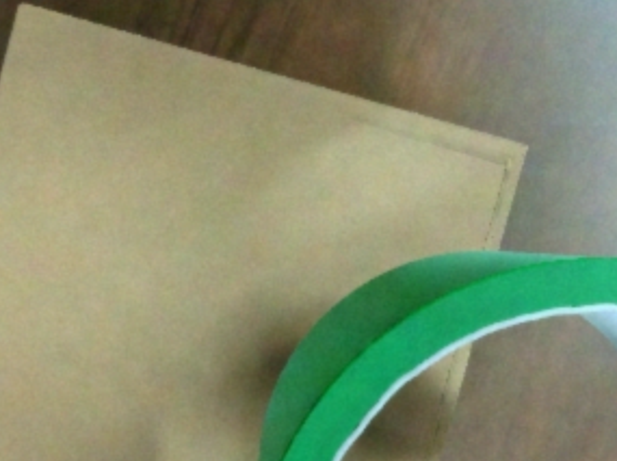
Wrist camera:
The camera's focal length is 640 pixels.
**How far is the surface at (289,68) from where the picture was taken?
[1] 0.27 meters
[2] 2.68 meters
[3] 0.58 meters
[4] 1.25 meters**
1

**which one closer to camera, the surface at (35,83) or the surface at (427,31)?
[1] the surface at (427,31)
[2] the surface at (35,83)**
2

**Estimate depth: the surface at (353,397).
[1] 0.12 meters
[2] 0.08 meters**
2

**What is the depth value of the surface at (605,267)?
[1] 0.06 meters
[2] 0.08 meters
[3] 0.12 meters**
2

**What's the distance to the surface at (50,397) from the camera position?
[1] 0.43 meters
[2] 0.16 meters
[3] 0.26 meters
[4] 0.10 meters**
2

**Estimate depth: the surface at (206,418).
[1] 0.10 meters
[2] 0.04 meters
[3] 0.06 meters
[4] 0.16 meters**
4

